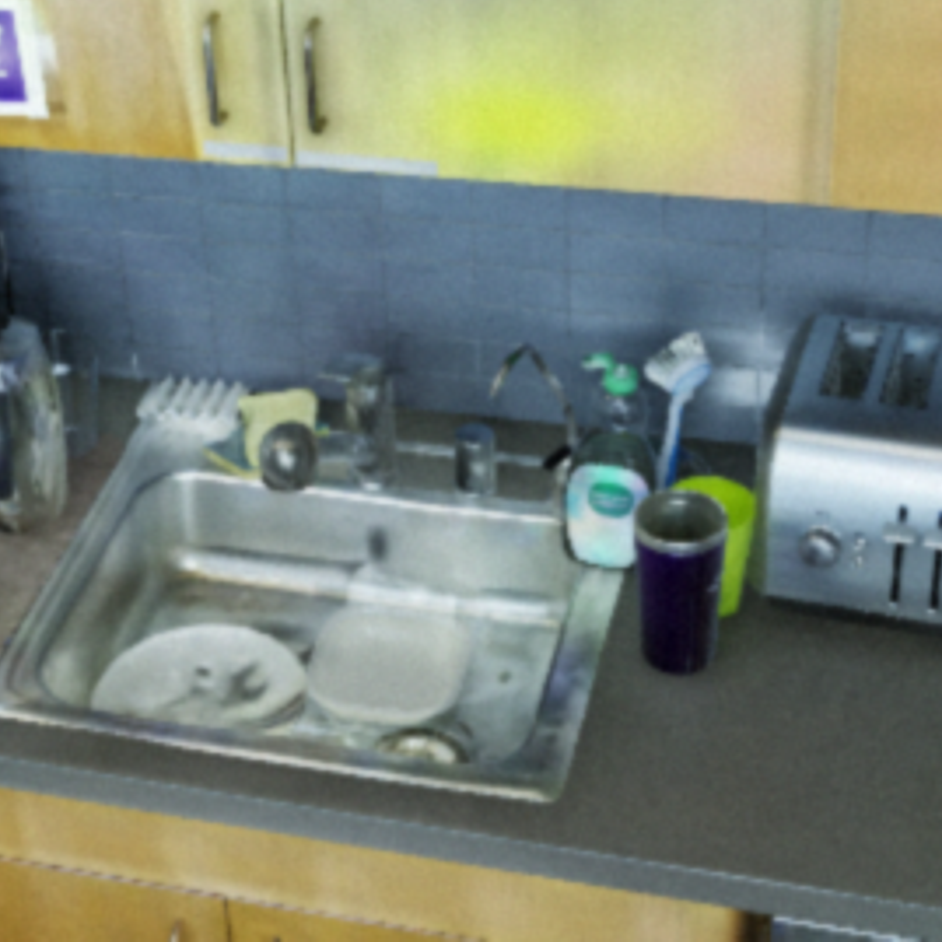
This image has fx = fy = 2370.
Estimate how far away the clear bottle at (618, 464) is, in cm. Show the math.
Physical size ≈ 8.1 cm
Edges: (571, 457), (657, 471)
Size in the image = √((657 - 571)² + (471 - 457)²) = 87 px
Depth = focal length × physical size / size in the image = 2370 × 8.1 / 87 = 220.7 cm
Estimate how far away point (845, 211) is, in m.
2.285
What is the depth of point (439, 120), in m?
2.012
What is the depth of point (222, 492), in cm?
250.3
